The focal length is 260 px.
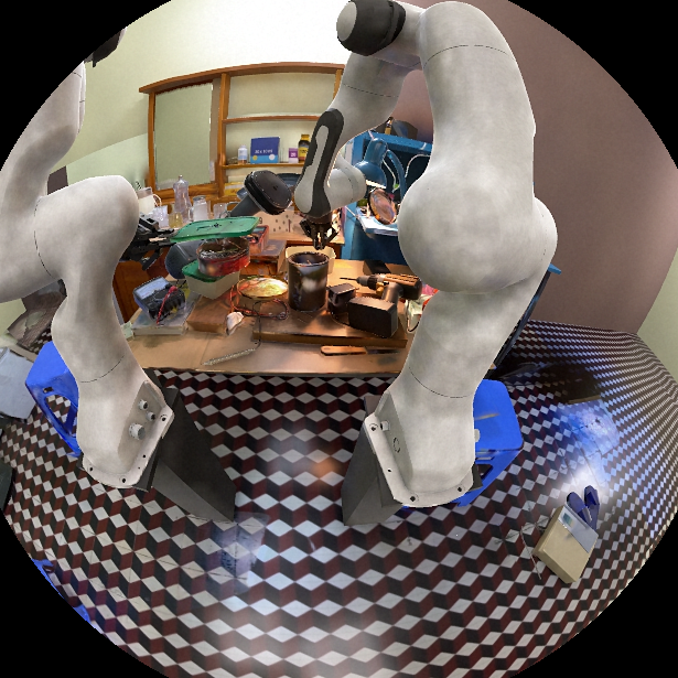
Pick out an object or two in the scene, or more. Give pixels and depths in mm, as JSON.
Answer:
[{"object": "blue desk lamp", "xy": [373, 155], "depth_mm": 583}, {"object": "magnifier", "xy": [388, 213], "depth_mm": 595}, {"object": "beige box", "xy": [559, 533], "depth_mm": 574}, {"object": "wooden board", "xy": [314, 332], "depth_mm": 566}, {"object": "open metal can", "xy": [301, 283], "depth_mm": 575}]

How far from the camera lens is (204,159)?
1071 mm

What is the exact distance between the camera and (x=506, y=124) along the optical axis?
13.0cm

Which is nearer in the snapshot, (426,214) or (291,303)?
(426,214)

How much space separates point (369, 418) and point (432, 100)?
0.448 meters

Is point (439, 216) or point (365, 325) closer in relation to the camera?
point (439, 216)

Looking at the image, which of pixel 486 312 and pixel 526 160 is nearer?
pixel 526 160

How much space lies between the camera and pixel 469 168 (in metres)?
0.138

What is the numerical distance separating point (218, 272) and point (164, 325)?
0.186 m

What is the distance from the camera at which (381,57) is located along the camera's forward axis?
202 mm

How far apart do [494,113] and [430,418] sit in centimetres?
34.4

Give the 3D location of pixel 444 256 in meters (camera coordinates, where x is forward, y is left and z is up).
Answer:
(0.157, -0.070, 0.055)

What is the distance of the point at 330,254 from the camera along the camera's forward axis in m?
0.917

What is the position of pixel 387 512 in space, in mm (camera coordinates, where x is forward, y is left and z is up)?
(630, -140, -499)

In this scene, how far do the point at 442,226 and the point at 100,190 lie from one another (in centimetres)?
33.2

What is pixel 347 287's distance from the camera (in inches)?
24.01

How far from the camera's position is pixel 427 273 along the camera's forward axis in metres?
0.180

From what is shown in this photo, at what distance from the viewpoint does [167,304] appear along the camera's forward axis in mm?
526
